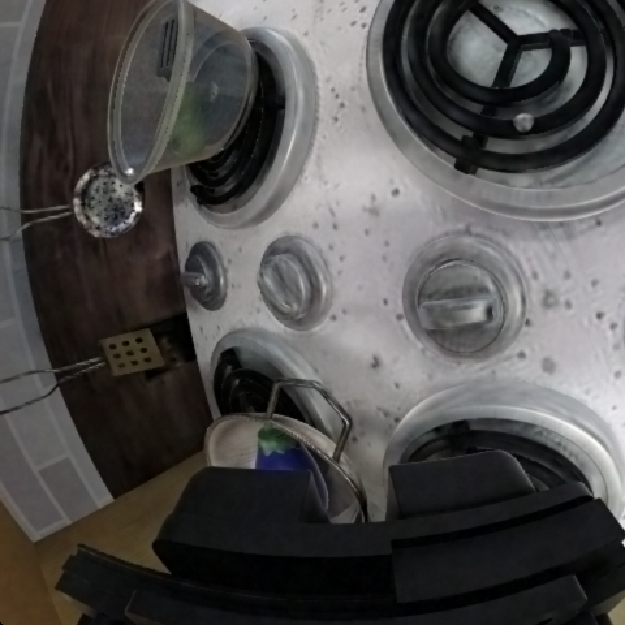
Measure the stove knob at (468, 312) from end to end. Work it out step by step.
Real size ≈ 3.5 cm
Edges: (430, 274), (495, 339)
Size in pixels = √((495 − 430)² + (339 − 274)²) = 92 px
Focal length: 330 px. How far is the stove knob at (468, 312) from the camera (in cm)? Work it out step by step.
Depth = focal length × real size / size in pixels = 330 × 3.5 / 92 = 12.6 cm
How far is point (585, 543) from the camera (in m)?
0.02
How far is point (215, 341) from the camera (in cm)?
25.5
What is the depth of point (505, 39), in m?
0.08
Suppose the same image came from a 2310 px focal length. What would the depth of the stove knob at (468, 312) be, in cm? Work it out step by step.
Depth = focal length × real size / size in pixels = 2310 × 3.5 / 92 = 87.9 cm
